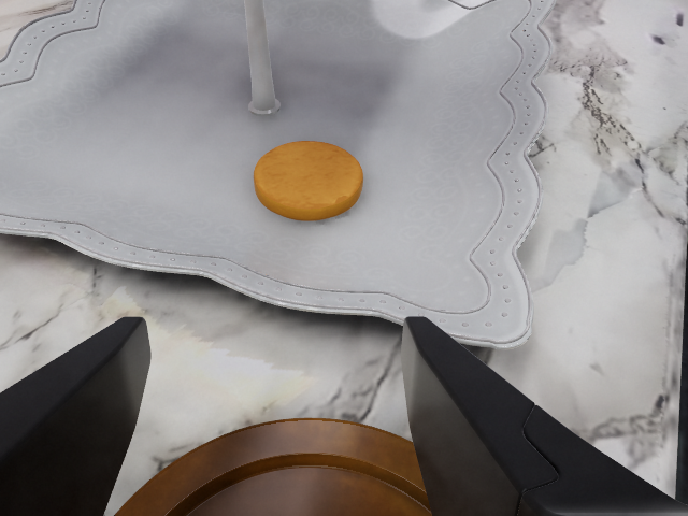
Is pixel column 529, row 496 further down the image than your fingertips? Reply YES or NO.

YES.

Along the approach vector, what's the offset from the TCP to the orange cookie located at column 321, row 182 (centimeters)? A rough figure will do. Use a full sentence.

To be level with the orange cookie located at column 321, row 182, the gripper must still advance 11 centimeters.

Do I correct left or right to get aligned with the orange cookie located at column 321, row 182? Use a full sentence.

Relative to my fingers, the orange cookie located at column 321, row 182 is on my right.

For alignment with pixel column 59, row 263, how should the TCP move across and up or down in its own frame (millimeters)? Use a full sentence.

The gripper should go 84 millimeters to the left and 28 millimeters down.

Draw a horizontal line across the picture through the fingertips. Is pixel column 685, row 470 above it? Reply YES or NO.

NO.

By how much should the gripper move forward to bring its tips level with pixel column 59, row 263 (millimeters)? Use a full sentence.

The along-axis distance from the fingertips to pixel column 59, row 263 works out to 88 millimeters.

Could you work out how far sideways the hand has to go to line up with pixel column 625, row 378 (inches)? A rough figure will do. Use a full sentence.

The lateral offset of pixel column 625, row 378 from the gripper fingertips is 4 inches to the right.

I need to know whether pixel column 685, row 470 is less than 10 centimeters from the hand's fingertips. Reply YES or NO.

NO

